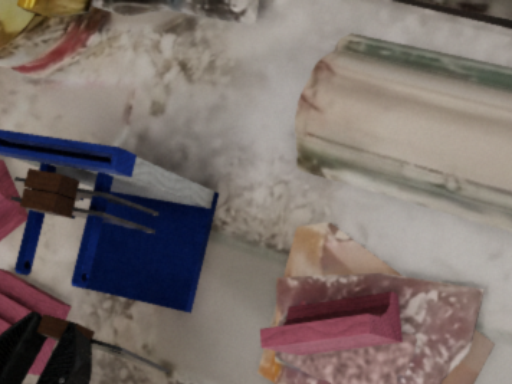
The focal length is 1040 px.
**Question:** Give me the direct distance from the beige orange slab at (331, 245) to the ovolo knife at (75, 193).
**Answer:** ~0.215 m

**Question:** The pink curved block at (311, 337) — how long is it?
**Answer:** Roughly 0.111 m at its longest.

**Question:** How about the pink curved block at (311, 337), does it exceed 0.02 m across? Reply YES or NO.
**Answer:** YES

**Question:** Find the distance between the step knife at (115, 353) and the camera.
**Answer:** I'd say 0.827 m.

